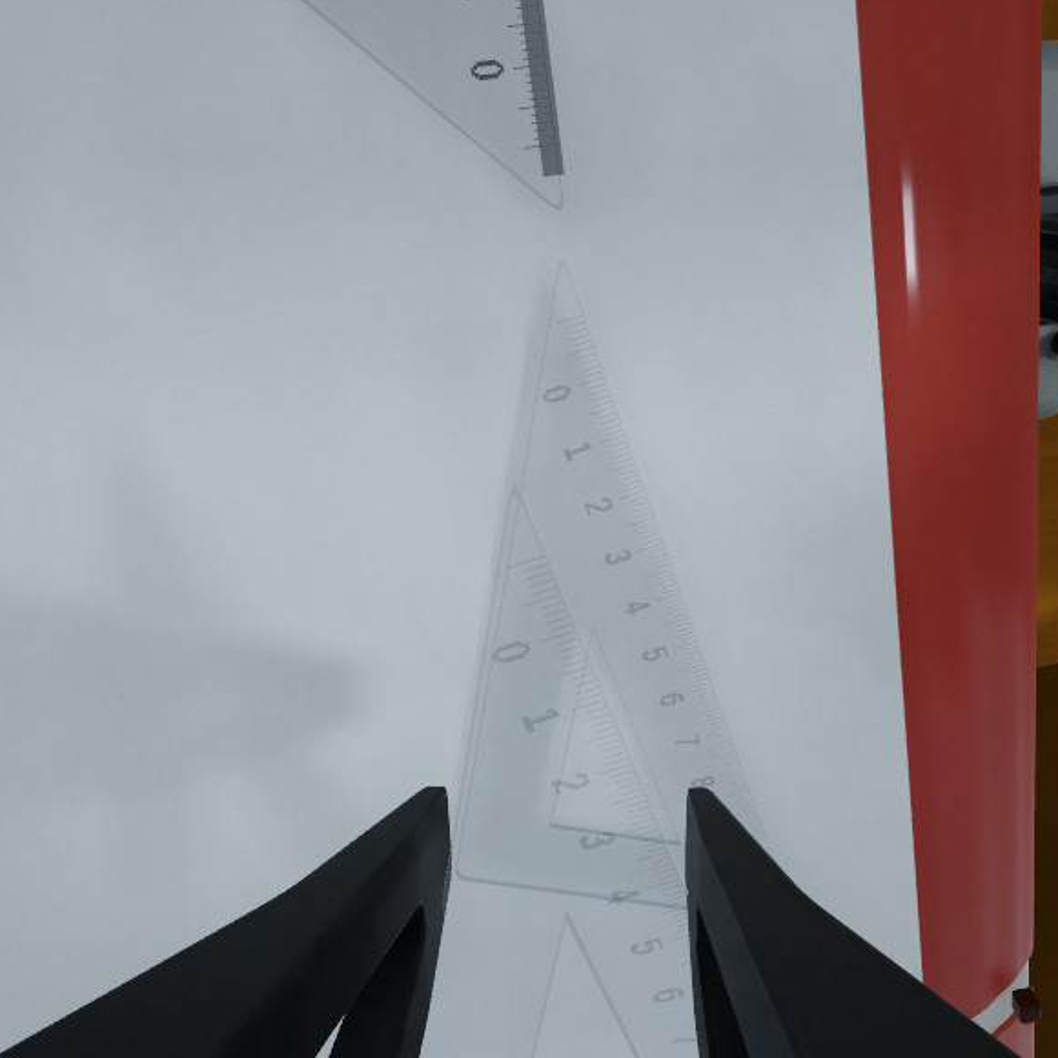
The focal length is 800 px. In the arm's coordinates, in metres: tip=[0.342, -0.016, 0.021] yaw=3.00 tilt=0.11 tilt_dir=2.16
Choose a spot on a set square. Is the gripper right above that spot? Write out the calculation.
Set square: pixel (478, 4)
Spot straight below the gripper: (564, 673)
Gap right in the picture ~ -0.009 m
Gap up in the picture ~ 0.104 m
Picture right, in the arm's axes = (cos(yaw), sin(yaw)) = (cos(3.00), sin(3.00)) = (-0.990, 0.141)
Picture up, in the arm's axes = (-sin(yaw), cos(yaw)) = (-0.141, -0.990)
Move = gap right * picture right + gap up * picture up = -0.009 * (-0.990, 0.141) + 0.104 * (-0.141, -0.990) = (-0.006, -0.104) m
New position = tip + move = (0.342, -0.016) + (-0.006, -0.104) = (0.336, -0.120) m
Length of the move = sqrt((-0.006)**2 + (-0.104)**2) = 0.104 m
Lined up (within 0.02 m)? 0.104 >= 0.02, so no
